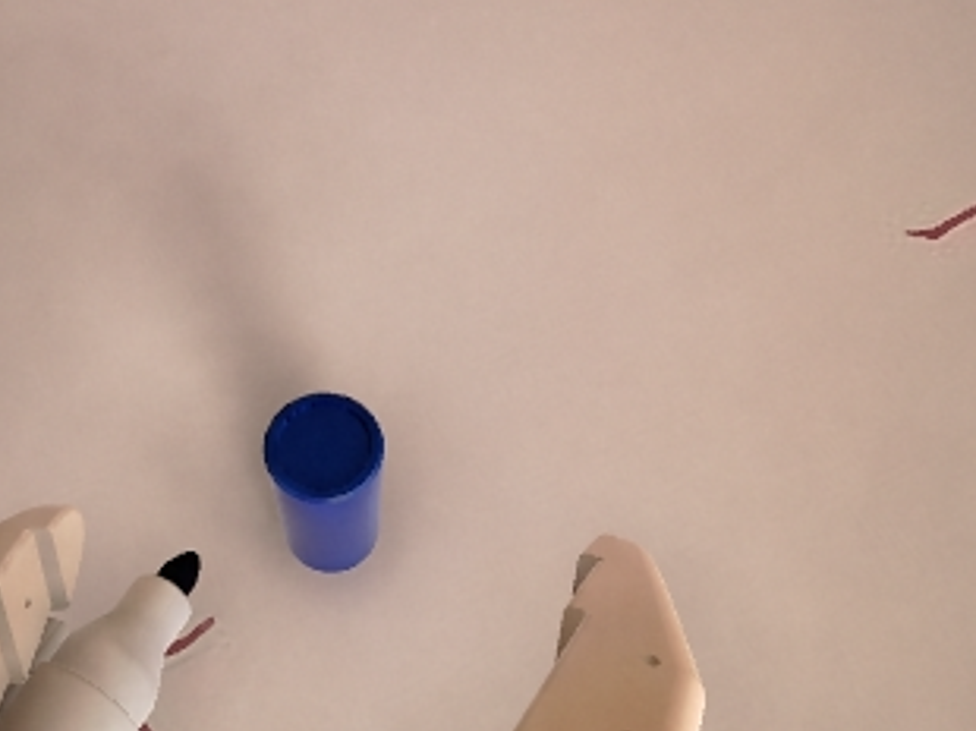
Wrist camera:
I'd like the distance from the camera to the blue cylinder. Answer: 0.117 m
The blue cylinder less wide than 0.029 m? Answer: yes
